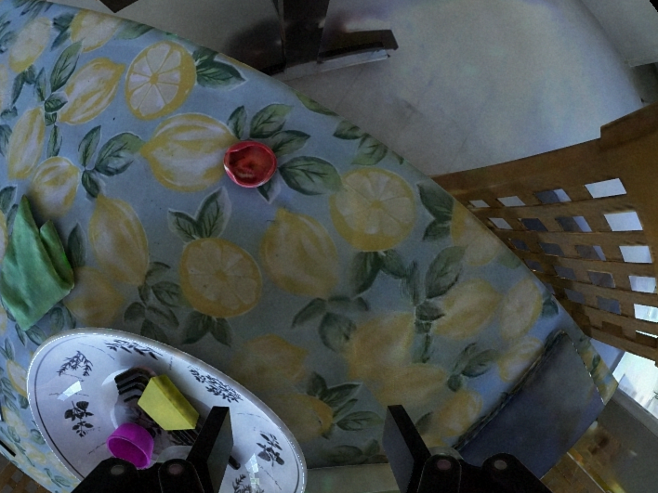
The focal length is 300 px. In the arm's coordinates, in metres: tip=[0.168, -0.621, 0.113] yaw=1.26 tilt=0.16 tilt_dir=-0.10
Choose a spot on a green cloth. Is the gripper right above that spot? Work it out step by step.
Green cloth: pixel (31, 258)
Where the gripper would land: (298, 296)
Gap right in the image ~ -0.287 m
Gap up in the image ~ 0.046 m
Image right, in the arm's axes = (cos(yaw), sin(yaw)) = (cos(1.26), sin(1.26)) = (0.306, 0.952)
Image up, in the arm's axes = (-sin(yaw), cos(yaw)) = (-0.952, 0.306)
Move = gap right * image right + gap up * image up = -0.287 * (0.306, 0.952) + 0.046 * (-0.952, 0.306) = (-0.132, -0.259) m
Target = tip + move = (0.168, -0.621) + (-0.132, -0.259) = (0.036, -0.880) m
Length of the move = sqrt((-0.132)**2 + (-0.259)**2) = 0.291 m
Lined up (within 0.02 m)? 0.291 >= 0.02, so no
